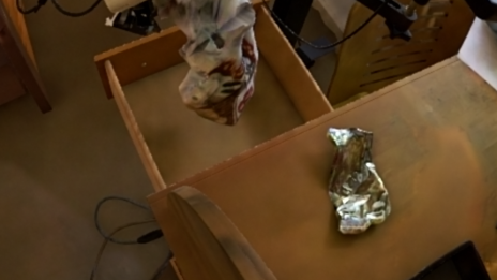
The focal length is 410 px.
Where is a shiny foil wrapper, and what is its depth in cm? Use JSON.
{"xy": [355, 189], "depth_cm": 61.4}
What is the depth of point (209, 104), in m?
0.65
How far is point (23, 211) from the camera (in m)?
1.28
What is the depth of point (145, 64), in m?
0.78
